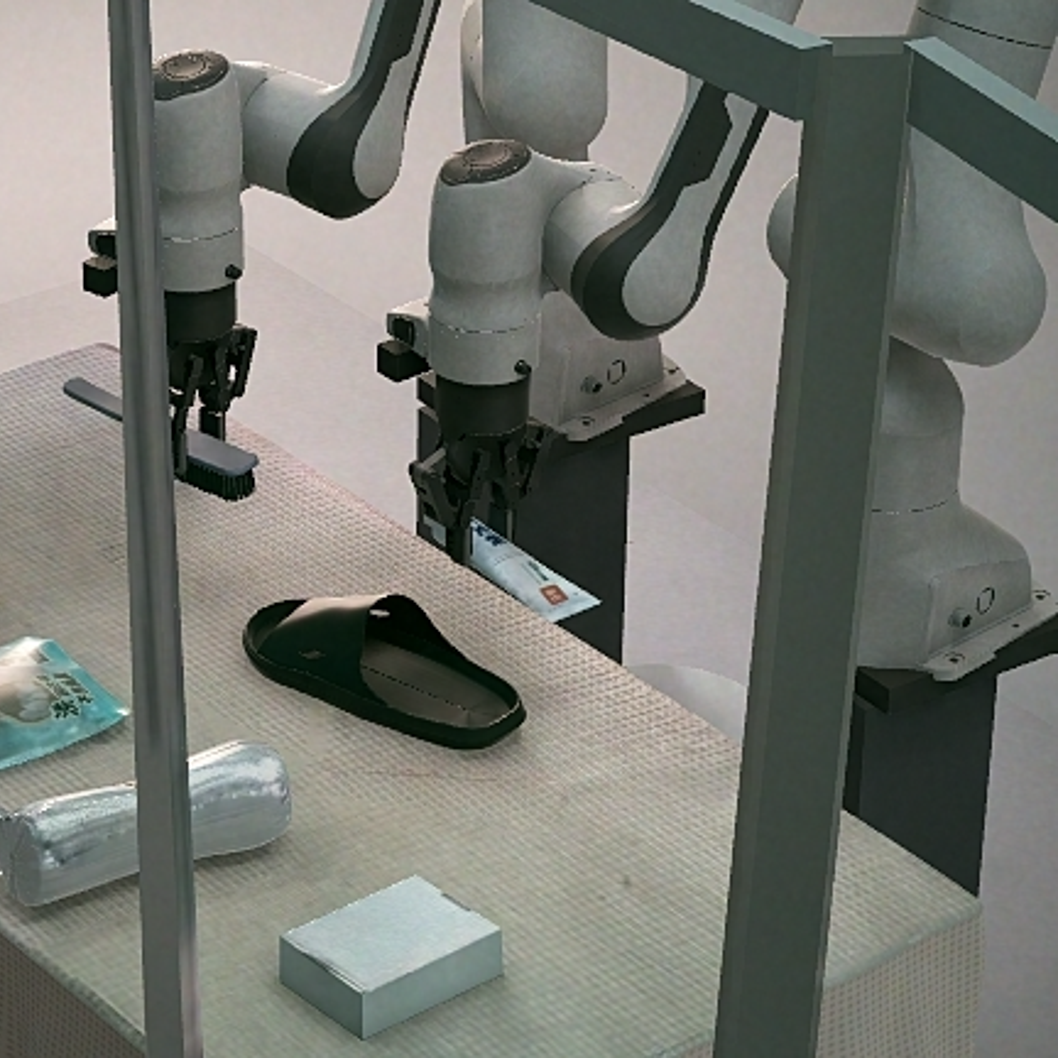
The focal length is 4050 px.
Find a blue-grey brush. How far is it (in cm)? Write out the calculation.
Position in the image: (228, 461)
Edges: (189, 456), (254, 483)
Span in pixels = √((254 − 189)² + (483 − 456)²) = 70 px
Actual span ≈ 5.8 cm
Depth = focal length × actual span ÷ span in pixels = 4050 × 5.8 ÷ 70 = 335.6 cm
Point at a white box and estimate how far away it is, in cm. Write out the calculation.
Position in the image: (451, 951)
Edges: (301, 997), (481, 916)
Span in pixels = √((481 − 301)² + (997 − 916)²) = 197 px
Actual span ≈ 14.4 cm
Depth = focal length × actual span ÷ span in pixels = 4050 × 14.4 ÷ 197 = 296.0 cm
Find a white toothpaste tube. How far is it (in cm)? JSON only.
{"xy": [530, 584], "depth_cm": 321.5}
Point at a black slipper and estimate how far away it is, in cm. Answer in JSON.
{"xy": [287, 645], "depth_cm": 330.9}
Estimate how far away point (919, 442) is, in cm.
318.7
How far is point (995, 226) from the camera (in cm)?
308.1
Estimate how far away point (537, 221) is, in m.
3.114
